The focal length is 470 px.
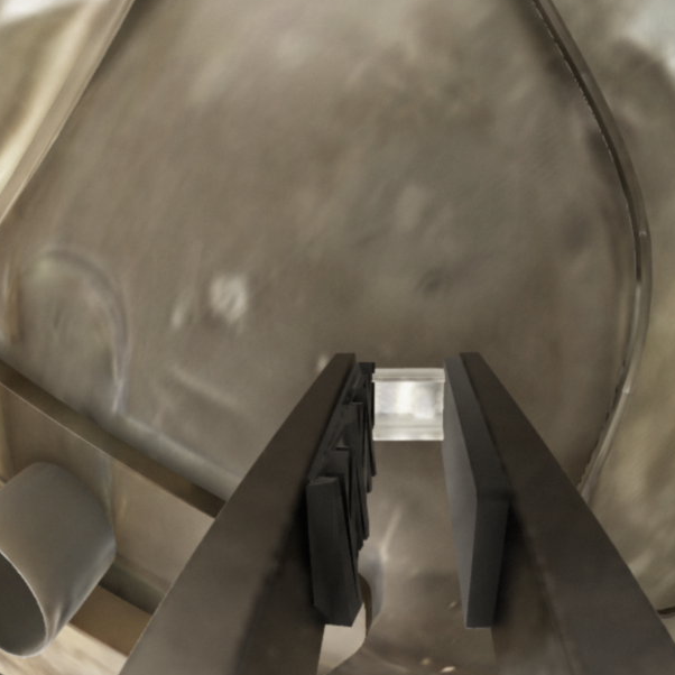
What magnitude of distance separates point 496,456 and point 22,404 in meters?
0.146

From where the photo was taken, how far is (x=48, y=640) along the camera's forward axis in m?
0.099

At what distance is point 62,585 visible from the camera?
10.7 centimetres

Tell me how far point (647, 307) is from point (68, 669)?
243 millimetres

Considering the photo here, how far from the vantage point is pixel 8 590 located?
12.0 centimetres

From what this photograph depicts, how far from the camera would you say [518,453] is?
44 mm

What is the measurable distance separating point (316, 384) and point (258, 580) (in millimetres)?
42

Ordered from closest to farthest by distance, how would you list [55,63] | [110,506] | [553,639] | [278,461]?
[553,639], [278,461], [55,63], [110,506]

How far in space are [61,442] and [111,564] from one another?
50mm

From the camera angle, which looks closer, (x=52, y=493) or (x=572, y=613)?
(x=572, y=613)

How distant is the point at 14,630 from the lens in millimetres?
108

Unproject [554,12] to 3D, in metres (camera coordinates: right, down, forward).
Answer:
(0.046, -0.082, 0.087)

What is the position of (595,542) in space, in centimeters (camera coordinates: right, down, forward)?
(1.9, 1.5, 2.9)

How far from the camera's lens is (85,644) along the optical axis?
0.130 metres

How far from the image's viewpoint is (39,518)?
11.2cm

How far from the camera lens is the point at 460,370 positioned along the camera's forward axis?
7.5 cm

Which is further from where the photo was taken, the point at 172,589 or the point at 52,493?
the point at 52,493

